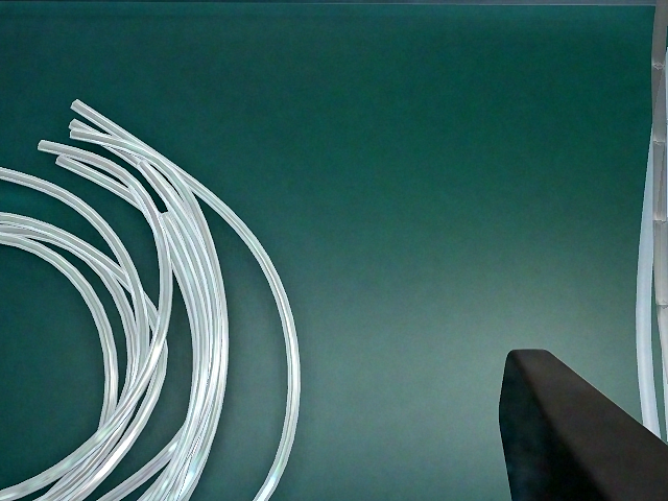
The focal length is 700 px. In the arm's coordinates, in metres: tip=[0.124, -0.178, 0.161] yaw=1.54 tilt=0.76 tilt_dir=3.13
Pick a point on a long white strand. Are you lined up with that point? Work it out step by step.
Long white strand: at (80, 453)
Where the gripper would land if lowered vertically: (315, 418)
Gap right in the image ≈ -0.085 m
Gap up in the image ≈ -0.014 m
Image right, in the arm's axes = (cos(yaw), sin(yaw)) = (cos(1.54), sin(1.54)) = (0.031, 1.000)
Image up, in the arm's axes = (-sin(yaw), cos(yaw)) = (-1.000, 0.031)
Move = gap right * image right + gap up * image up = -0.085 * (0.031, 1.000) + (-0.014) * (-1.000, 0.031) = (0.011, -0.085) m
New position = tip + move = (0.124, -0.178) + (0.011, -0.085) = (0.135, -0.263) m
Distance to move = sqrt(0.011^2 + (-0.085)^2) = 0.086 m
Lined up (within 0.02 m)? 0.086 >= 0.02, so no
